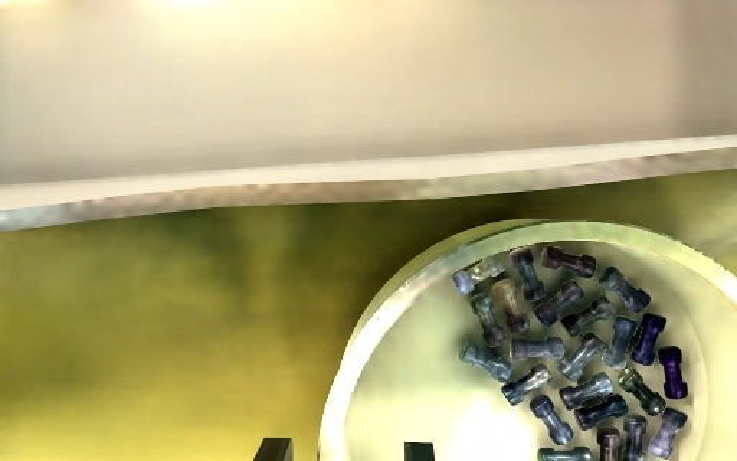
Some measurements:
The dark dumbbell-shaped peg at (654, 408) is how far from the camera? Use a full sentence.
From where the picture was taken, the dark dumbbell-shaped peg at (654, 408) is about 20.2 centimeters away.
Which one's closer to my fingers, the spot at (36, 153) or the spot at (444, 140)? Use a full sentence.
When the spot at (36, 153) and the spot at (444, 140) are compared by distance to the fingertips, the closer is the spot at (444, 140).
Which side of the fingers is the dark dumbbell-shaped peg at (654, 408) on, and how far over? Use a full sentence.
The left/right displacement of the dark dumbbell-shaped peg at (654, 408) relative to the tool tip is 8.8 centimeters to the right.
How big is the sideways gap from the hand to the spot at (672, 61), and which way? Use a full sentence.
To be in line with the spot at (672, 61), the fingertips should slide 8.7 centimeters to the right.
What is the forward (approach-axis) distance from the jaw tips to the spot at (672, 61)? Use a full sentence.
Ignoring sideways offset, the spot at (672, 61) is ahead of the fingertips along the tool axis by 4.7 centimeters.
For the gripper to line up with the spot at (672, 61), what vertical move in the gripper frame is needed? Use a full sentence.
On the wrist cam picture, the spot at (672, 61) is away from where the fingers aim, vertically, by 10.1 centimeters up.
